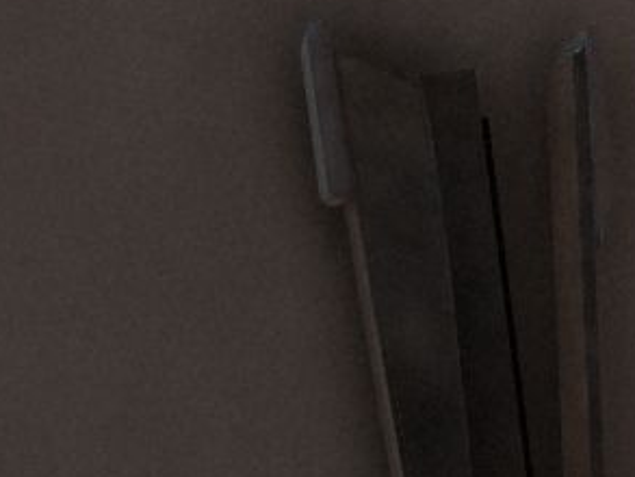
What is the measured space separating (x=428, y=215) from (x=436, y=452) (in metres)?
0.03

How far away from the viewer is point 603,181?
18.3 centimetres

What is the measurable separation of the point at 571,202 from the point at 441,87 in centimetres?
2.2

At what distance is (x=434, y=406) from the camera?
181 mm

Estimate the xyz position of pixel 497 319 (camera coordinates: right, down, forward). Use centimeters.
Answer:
(2.2, 1.0, 18.4)

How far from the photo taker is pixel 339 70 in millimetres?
182

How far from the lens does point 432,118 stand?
185 millimetres

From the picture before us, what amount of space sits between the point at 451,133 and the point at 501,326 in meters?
0.03

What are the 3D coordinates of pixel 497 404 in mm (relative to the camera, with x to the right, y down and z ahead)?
(22, 20, 184)

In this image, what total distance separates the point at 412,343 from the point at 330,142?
0.03m

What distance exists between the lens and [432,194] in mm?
182

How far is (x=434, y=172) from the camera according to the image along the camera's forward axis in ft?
0.60

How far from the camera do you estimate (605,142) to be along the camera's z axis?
0.602 feet

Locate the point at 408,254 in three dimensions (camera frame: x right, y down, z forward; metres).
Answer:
(0.011, 0.002, 0.182)

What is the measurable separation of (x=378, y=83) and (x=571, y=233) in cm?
3.2

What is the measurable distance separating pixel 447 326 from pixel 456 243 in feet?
0.04

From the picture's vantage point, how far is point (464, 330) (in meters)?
0.18

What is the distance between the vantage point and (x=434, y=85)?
0.18 m
